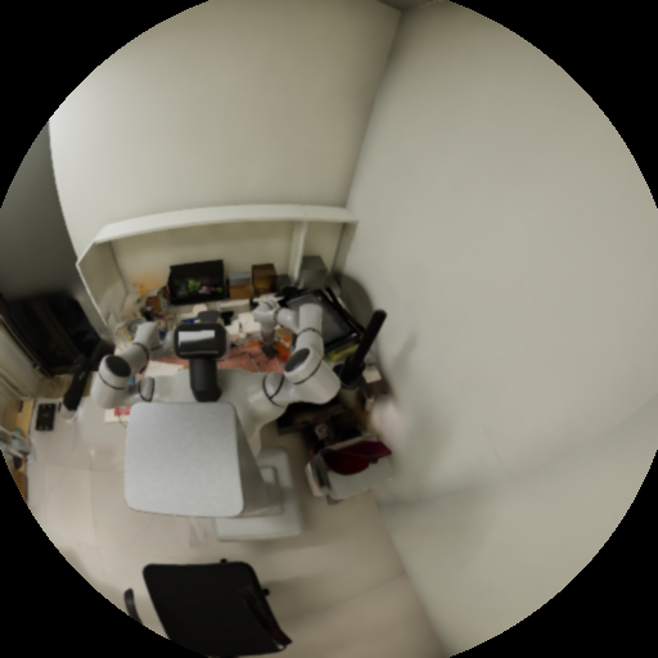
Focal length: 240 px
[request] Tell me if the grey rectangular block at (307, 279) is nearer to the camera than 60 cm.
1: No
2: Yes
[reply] 1
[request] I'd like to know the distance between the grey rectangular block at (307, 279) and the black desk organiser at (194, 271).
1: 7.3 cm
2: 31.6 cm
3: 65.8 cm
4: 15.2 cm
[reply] 3
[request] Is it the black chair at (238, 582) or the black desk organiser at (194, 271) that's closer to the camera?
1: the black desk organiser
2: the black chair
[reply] 2
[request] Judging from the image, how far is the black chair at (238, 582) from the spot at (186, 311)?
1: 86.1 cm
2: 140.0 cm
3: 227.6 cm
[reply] 2
